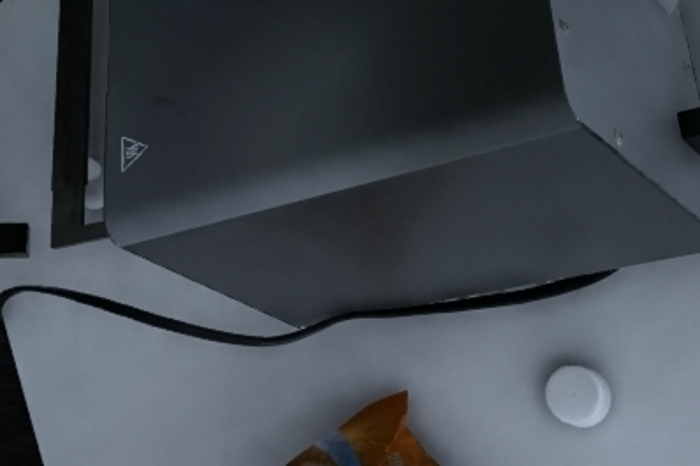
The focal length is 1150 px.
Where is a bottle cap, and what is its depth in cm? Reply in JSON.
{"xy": [581, 391], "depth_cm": 52.3}
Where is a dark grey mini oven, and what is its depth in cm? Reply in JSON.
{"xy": [407, 14], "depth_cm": 41.6}
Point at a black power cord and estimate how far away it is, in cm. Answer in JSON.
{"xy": [493, 299], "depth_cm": 55.6}
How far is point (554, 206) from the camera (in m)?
0.44
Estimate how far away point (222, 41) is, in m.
0.47
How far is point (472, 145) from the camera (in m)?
0.39
